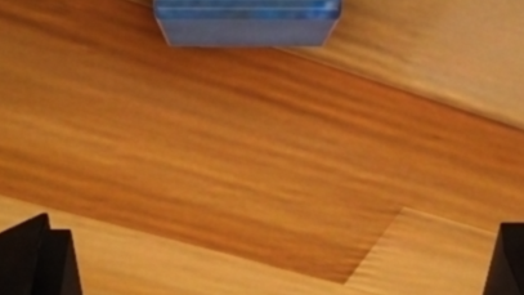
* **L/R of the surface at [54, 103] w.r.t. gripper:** Left
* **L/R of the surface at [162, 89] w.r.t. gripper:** Left
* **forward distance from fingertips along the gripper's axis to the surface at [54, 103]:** 0.060 m
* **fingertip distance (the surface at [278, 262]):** 0.091 m
